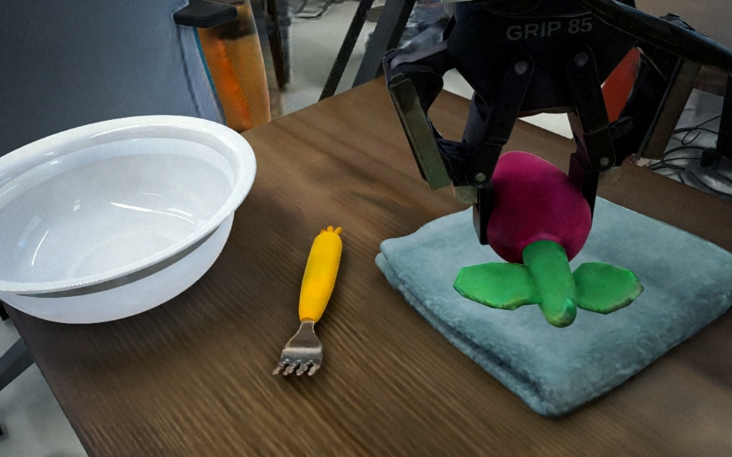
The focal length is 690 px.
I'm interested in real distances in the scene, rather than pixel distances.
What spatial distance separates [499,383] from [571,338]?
0.047 m

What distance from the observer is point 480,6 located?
272 millimetres

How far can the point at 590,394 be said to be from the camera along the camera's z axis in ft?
1.164

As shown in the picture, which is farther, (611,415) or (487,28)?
(611,415)

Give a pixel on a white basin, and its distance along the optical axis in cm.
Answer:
[73, 228], 52.7 cm

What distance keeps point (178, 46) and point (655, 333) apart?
3.092ft

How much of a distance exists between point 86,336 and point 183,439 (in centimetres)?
11.8

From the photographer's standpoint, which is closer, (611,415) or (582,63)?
(582,63)

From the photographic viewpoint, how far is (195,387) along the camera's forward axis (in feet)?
1.315

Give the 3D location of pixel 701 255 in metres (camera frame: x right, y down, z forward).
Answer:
(0.209, 0.017, 0.430)

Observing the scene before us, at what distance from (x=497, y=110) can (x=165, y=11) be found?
2.990 ft

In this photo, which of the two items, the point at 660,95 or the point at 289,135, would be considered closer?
the point at 660,95

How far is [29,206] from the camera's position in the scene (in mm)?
508

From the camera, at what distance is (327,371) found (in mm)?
402

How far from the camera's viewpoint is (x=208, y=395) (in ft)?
1.296

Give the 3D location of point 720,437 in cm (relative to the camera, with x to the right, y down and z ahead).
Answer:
(17.7, 10.4, 34.5)

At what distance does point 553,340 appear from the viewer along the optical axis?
372 mm

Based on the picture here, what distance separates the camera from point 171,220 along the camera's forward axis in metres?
0.532
